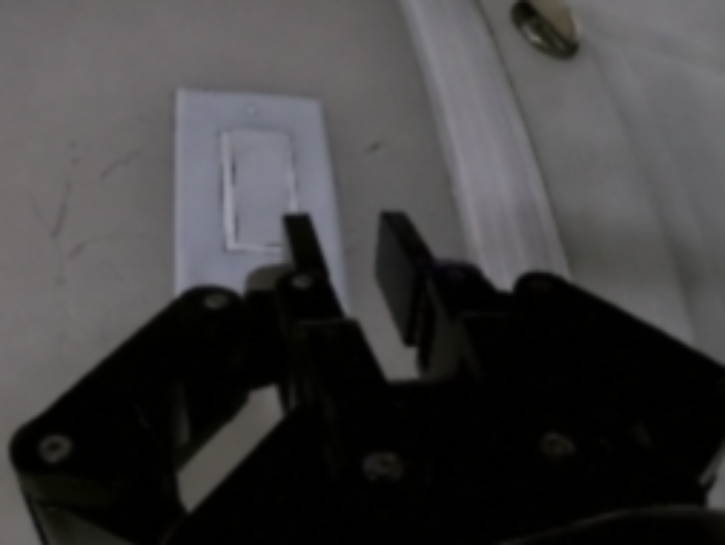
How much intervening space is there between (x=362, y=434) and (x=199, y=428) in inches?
1.84

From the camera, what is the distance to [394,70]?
1.153 ft

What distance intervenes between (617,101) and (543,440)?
45.1cm

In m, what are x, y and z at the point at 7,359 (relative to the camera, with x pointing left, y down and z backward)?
(0.143, 0.036, -0.213)

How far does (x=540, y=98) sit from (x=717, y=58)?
341 millimetres

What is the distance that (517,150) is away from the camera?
1.137ft

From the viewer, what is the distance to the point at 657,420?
103mm

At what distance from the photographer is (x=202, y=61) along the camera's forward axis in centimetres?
30.6

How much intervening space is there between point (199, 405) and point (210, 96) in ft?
0.690

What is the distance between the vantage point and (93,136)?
0.267 m

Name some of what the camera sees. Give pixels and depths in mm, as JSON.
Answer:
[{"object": "white light switch rocker", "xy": [259, 173], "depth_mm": 277}]

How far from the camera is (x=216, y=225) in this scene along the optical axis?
26.1 centimetres

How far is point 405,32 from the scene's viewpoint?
1.217ft

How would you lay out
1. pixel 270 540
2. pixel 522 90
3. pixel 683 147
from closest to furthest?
pixel 270 540
pixel 522 90
pixel 683 147

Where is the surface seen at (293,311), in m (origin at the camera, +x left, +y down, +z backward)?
(0.013, 0.007, -0.115)

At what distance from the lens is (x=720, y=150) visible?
0.477 metres

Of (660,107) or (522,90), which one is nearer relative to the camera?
(522,90)
